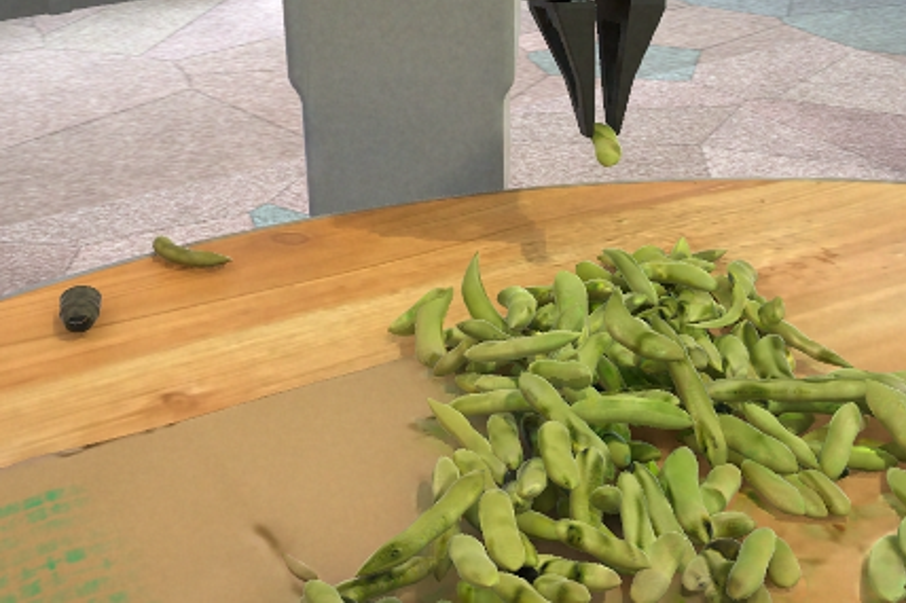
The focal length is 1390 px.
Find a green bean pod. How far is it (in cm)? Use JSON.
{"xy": [606, 153], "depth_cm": 70.8}
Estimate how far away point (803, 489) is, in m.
0.544
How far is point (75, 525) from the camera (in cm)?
52.6
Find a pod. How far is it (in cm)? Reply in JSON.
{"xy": [430, 316], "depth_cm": 65.1}
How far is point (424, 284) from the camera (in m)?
0.727
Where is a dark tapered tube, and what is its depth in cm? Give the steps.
Location: (85, 312)
Edges: (80, 285), (80, 331)
Apparent size = 331 - 285 = 46 px
Physical size ~ 2.4 cm
Distance = focal length * physical size / apparent size = 1390 * 2.4 / 46 = 72.5 cm
